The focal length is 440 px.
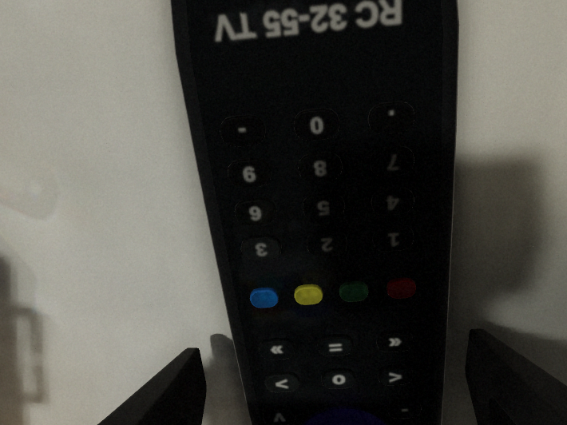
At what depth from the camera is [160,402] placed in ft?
0.278

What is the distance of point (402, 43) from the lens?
0.228 feet

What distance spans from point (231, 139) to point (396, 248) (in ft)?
0.124

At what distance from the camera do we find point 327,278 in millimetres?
91

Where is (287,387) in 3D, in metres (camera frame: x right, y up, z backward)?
(0.001, -0.040, -0.104)

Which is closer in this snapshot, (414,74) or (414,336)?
(414,74)

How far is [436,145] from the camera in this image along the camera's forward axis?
3.02 inches

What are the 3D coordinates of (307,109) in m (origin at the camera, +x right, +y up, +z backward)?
(0.004, 0.018, -0.075)

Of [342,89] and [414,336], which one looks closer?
[342,89]

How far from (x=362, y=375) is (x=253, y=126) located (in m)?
0.063

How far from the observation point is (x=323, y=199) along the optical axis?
0.082 m

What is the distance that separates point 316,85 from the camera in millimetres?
73

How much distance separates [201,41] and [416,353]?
78 mm

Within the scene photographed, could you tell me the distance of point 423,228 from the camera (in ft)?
0.277

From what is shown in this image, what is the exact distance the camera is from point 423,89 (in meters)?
0.073

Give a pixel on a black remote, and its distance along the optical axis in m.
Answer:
(277, 37), 0.070 m
